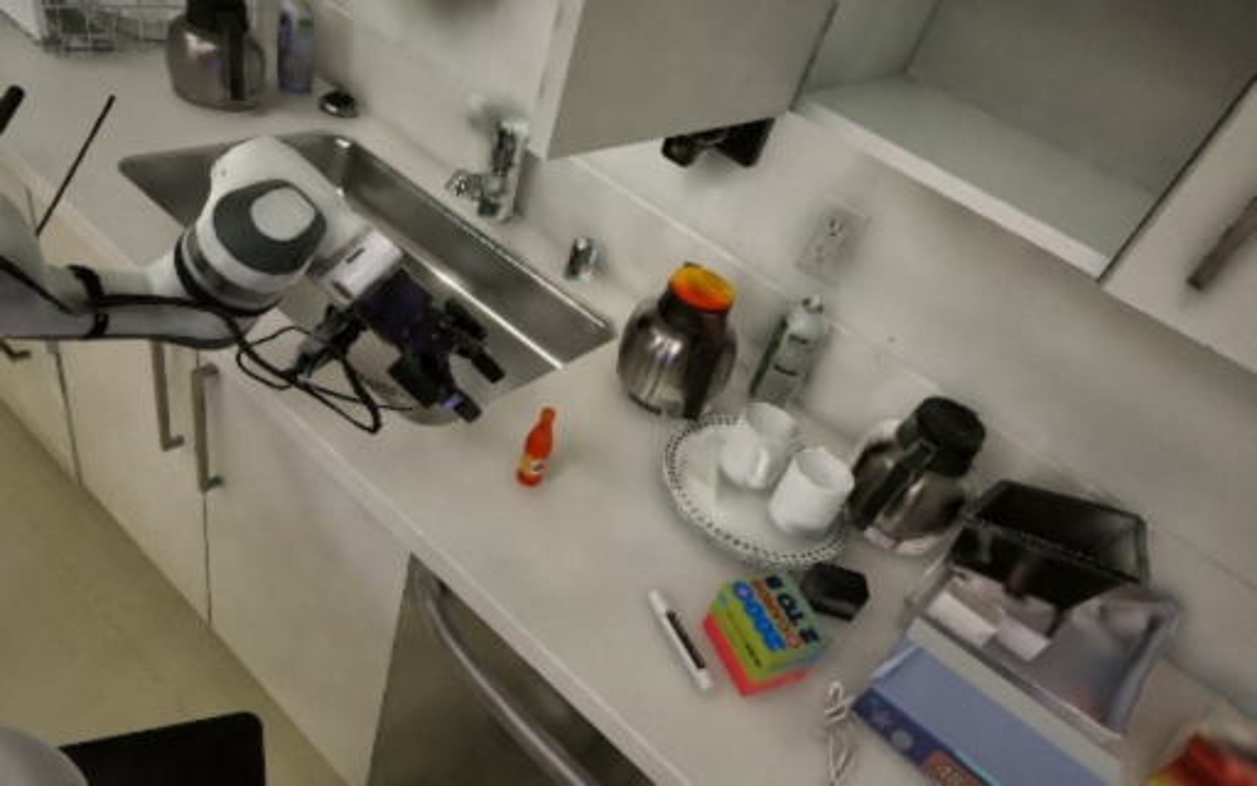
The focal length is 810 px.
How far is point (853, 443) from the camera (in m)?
1.228
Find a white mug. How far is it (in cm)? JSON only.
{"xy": [821, 499], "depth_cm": 95.4}
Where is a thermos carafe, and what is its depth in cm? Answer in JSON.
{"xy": [902, 509], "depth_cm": 101.6}
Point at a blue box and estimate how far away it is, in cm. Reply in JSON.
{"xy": [990, 735], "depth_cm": 80.5}
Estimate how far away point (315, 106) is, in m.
1.560
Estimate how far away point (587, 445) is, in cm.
105.2
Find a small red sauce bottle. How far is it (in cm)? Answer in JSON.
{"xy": [541, 455], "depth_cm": 93.3}
